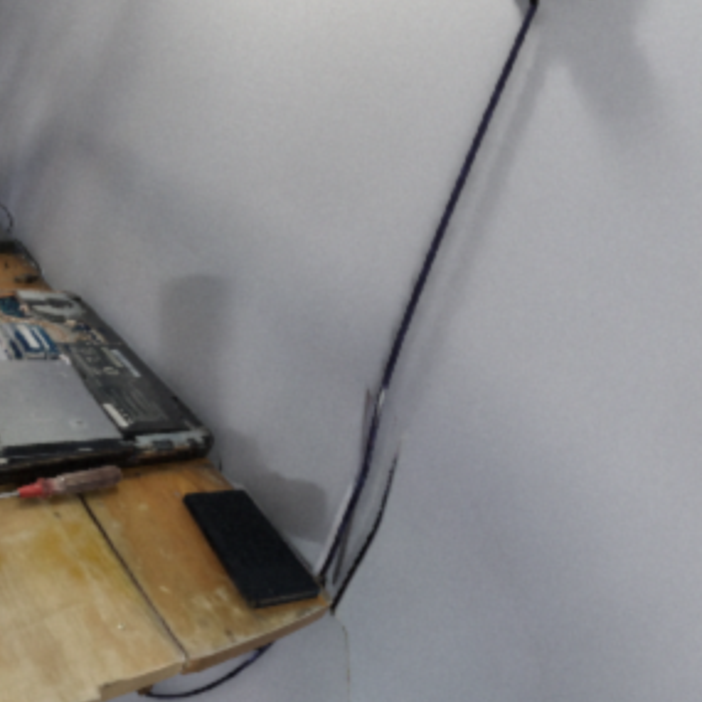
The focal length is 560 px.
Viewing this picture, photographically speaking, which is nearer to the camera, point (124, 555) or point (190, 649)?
point (190, 649)

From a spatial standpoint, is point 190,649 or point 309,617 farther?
point 309,617

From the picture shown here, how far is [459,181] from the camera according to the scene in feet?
1.155

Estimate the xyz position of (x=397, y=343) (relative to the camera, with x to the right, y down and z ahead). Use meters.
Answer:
(0.031, -0.005, 0.371)

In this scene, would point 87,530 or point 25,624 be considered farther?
point 87,530

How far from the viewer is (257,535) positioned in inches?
15.58

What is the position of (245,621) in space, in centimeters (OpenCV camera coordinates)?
(-6.4, 17.2, 32.0)

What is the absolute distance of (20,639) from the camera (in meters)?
0.224

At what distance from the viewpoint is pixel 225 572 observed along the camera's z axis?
35.4 centimetres

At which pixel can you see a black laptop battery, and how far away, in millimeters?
[121,402], 449 millimeters

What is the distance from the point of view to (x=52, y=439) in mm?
359

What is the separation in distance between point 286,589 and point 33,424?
8.87 inches

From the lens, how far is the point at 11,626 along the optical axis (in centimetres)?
22.7

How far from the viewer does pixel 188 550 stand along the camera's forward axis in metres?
0.356

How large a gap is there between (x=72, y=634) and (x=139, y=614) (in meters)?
0.046

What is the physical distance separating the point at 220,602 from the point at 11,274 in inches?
23.01

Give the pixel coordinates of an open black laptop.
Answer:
(33,331)

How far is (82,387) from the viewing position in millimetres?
443

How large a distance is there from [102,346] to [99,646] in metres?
0.352
